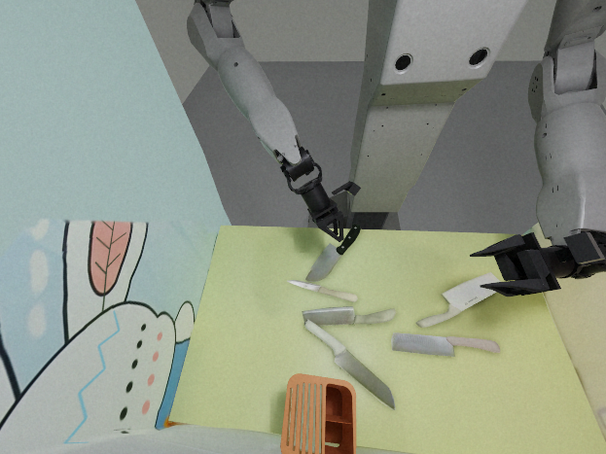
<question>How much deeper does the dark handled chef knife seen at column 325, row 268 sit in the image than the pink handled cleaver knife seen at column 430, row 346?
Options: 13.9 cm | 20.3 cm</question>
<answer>13.9 cm</answer>
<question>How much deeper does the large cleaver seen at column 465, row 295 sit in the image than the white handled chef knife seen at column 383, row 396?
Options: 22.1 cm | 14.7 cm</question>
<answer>14.7 cm</answer>
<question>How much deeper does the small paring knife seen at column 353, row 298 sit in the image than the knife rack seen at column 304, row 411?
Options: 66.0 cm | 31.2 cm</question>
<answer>31.2 cm</answer>
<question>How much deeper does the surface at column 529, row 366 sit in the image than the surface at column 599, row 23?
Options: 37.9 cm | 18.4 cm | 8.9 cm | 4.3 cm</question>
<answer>8.9 cm</answer>
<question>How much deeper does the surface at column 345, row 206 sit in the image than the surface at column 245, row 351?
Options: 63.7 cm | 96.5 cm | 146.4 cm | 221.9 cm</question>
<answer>63.7 cm</answer>
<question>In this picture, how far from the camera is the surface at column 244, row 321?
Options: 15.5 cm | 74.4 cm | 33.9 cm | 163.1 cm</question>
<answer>74.4 cm</answer>
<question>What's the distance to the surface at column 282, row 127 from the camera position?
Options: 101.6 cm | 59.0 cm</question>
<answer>59.0 cm</answer>
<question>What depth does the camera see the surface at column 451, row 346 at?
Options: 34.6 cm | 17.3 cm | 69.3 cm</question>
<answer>69.3 cm</answer>
